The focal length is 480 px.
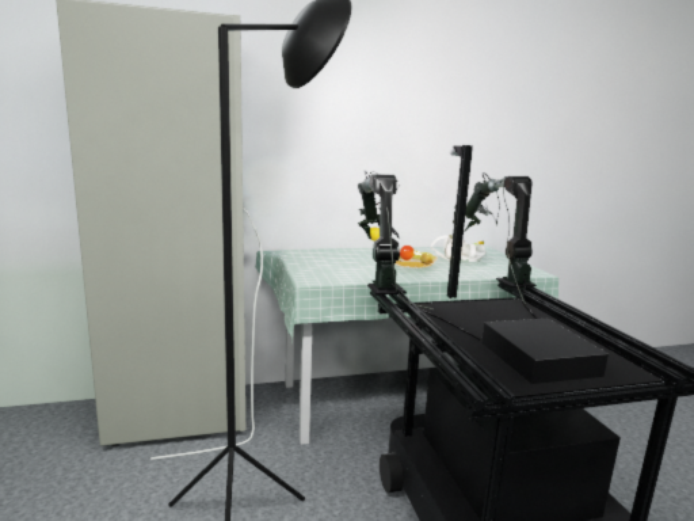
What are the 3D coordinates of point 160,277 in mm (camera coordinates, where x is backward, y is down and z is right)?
(-1902, 67, -737)

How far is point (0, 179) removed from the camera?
206.7cm

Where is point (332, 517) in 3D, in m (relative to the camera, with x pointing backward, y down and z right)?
(-1.741, 0.930, -0.052)

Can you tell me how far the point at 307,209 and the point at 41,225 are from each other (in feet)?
3.961

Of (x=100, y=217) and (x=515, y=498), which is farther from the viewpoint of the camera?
(x=100, y=217)

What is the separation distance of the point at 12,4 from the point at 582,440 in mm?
2585

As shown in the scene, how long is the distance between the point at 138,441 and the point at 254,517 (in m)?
0.661

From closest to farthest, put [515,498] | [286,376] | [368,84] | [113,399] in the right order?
[515,498] < [113,399] < [368,84] < [286,376]

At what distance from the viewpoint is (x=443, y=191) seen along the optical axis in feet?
8.603

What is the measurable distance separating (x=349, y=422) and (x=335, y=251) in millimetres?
846

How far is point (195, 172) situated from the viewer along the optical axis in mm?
1837

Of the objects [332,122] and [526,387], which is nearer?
[526,387]

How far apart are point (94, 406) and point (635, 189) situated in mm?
3272

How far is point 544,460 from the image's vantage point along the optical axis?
133.9 centimetres

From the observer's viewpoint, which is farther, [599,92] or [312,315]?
[599,92]

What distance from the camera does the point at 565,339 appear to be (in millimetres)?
1374

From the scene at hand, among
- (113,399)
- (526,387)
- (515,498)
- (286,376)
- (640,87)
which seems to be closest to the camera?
(526,387)

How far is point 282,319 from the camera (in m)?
2.571

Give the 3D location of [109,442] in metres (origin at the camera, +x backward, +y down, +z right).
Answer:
(-2.019, 0.766, -0.999)

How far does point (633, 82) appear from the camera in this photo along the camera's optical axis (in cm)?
275.1

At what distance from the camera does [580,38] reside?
259.7 centimetres

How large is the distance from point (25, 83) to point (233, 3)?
937mm

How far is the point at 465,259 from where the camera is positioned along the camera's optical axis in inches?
93.44
